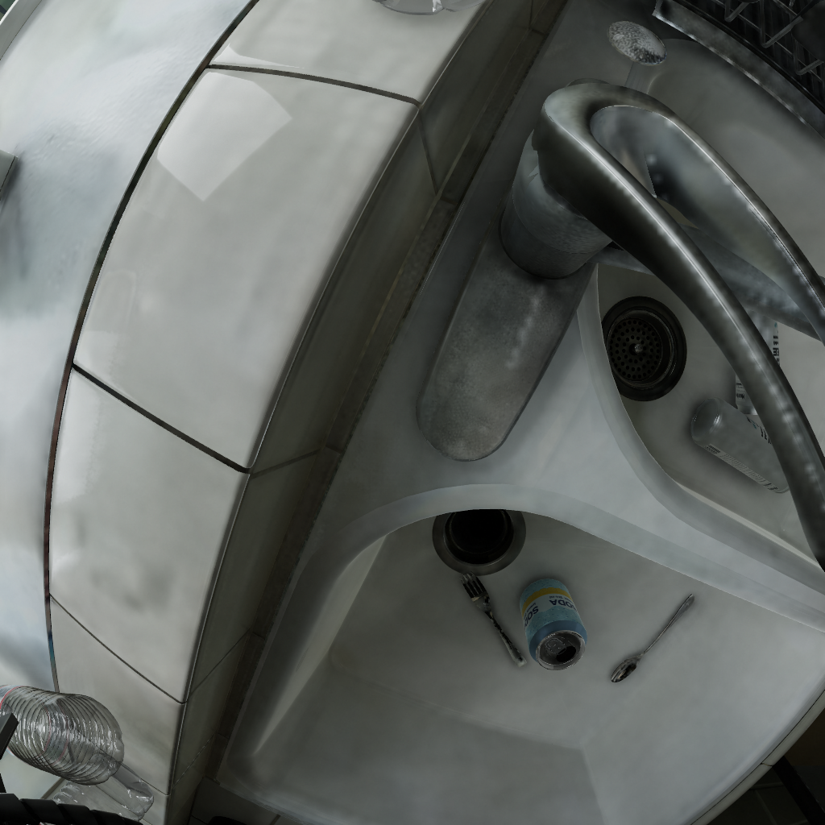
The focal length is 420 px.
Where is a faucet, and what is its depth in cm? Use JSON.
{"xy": [508, 291], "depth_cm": 19.9}
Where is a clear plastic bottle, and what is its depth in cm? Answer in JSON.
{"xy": [64, 731], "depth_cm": 13.0}
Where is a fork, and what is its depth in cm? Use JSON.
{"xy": [480, 599], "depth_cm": 49.6}
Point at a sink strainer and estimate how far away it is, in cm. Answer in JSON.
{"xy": [644, 351], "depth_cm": 42.4}
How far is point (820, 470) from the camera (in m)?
0.051
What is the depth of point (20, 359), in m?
0.151
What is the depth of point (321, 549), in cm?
24.0
